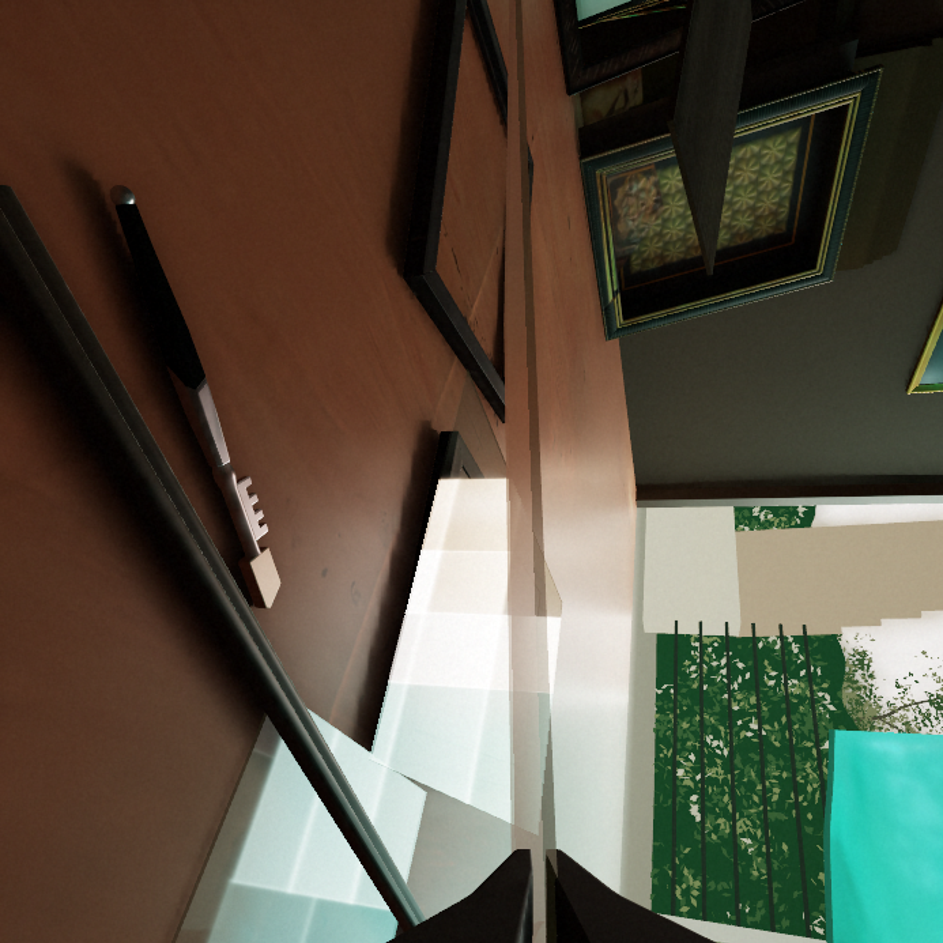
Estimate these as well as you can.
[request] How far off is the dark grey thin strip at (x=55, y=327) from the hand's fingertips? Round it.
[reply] approximately 21 cm
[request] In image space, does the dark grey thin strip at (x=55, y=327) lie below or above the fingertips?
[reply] above
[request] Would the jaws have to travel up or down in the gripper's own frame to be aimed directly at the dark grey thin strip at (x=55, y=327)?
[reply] up
